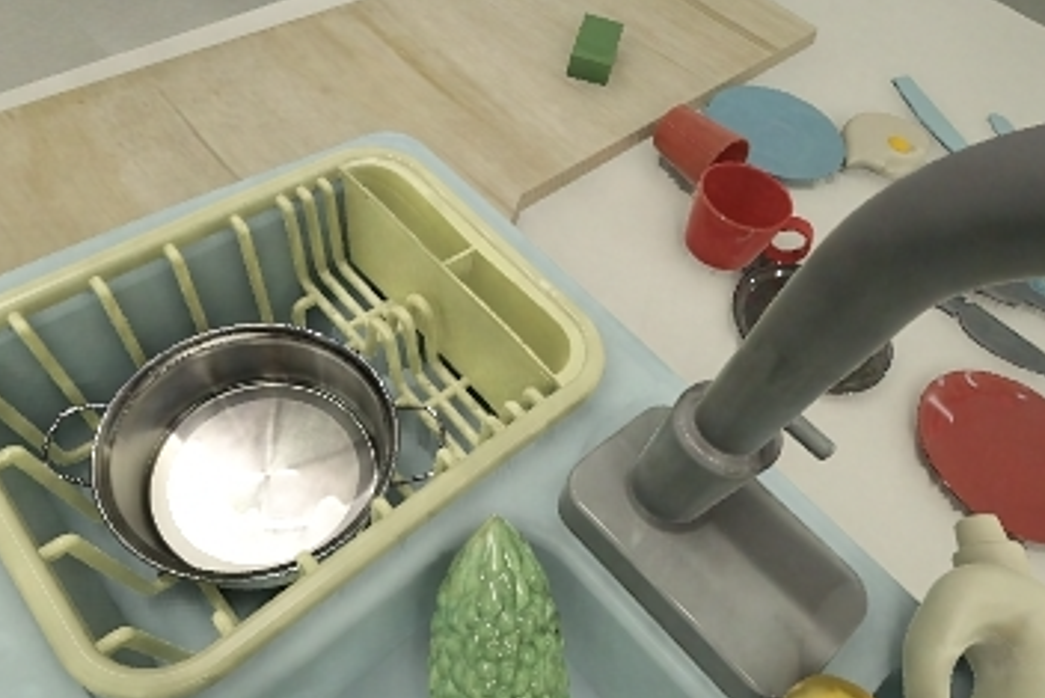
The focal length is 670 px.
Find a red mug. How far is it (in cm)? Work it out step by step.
Location: (743, 191)
Opposite edges: (685, 216), (801, 216)
Span in pixels = 801 − 685 = 116 px
Real span ≈ 6.7 cm
Distance from the camera = focal length × real span / span in pixels = 670 × 6.7 / 116 = 38.7 cm
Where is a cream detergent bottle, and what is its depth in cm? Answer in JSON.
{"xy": [1016, 634], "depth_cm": 18.0}
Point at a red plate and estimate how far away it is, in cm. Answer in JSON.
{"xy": [998, 458], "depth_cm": 36.5}
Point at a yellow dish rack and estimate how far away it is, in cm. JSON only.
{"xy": [550, 349], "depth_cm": 24.8}
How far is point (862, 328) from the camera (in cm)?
10.1
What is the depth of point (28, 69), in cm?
149.1
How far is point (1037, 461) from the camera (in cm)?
36.8
